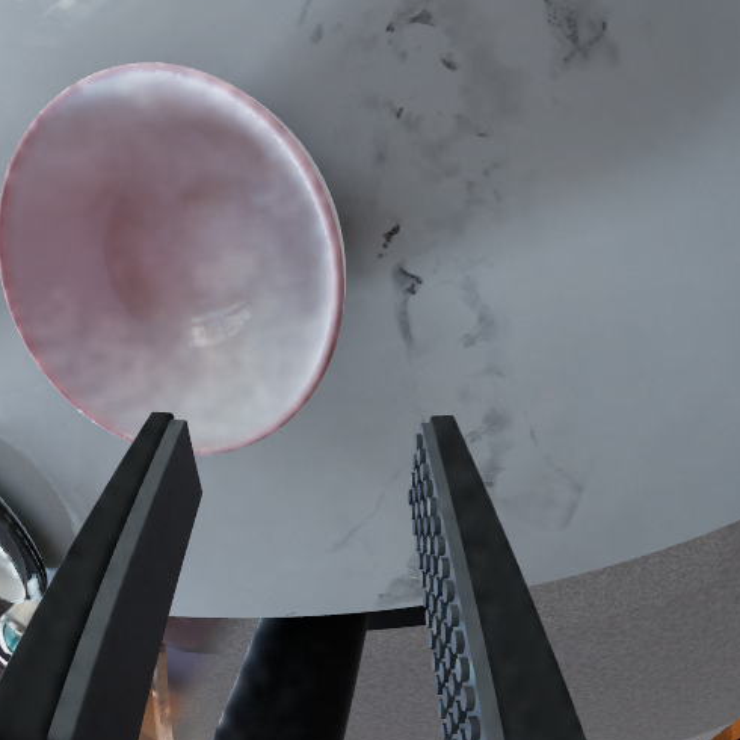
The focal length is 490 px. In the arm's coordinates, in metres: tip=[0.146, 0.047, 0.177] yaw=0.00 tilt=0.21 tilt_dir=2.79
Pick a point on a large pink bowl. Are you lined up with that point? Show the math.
Large pink bowl: at (200, 322)
Where the gripper would land: (383, 263)
Error right in the image ≈ -0.089 m
Error up in the image ≈ -0.029 m
Image right, in the arm's axes = (cos(yaw), sin(yaw)) = (cos(0.00), sin(0.00)) = (1.000, 0.000)
Image up, in the arm's axes = (-sin(yaw), cos(yaw)) = (0.000, 1.000)
Move = error right · image right + error up · image up = -0.089 · (1.000, 0.000) + (-0.029) · (0.000, 1.000) = (-0.089, -0.029) m
Goal = tip + move = (0.146, 0.047) + (-0.089, -0.029) = (0.057, 0.018) m
Distance to move = √((-0.089)² + (-0.029)²) = 0.094 m
Lined up (within 0.02 m)? 0.094 ≥ 0.02, so no
